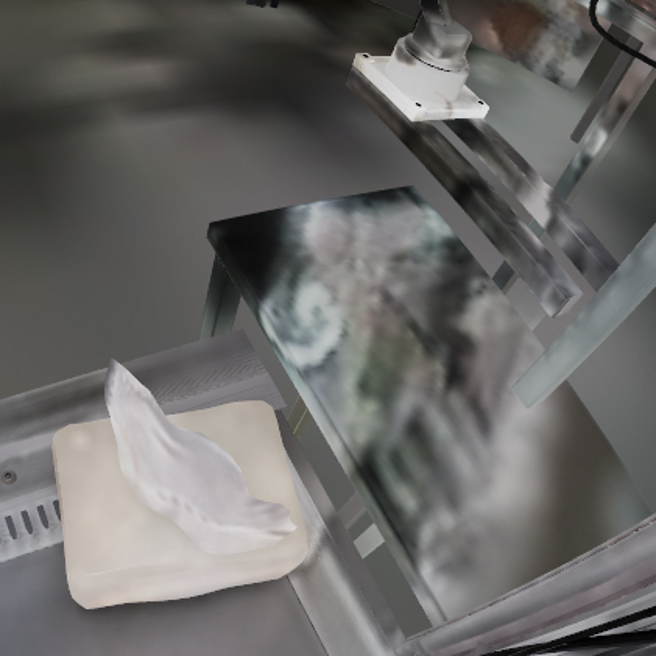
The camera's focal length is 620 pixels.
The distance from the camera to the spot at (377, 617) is 36.8 centimetres.
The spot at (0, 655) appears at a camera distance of 28.4 centimetres.
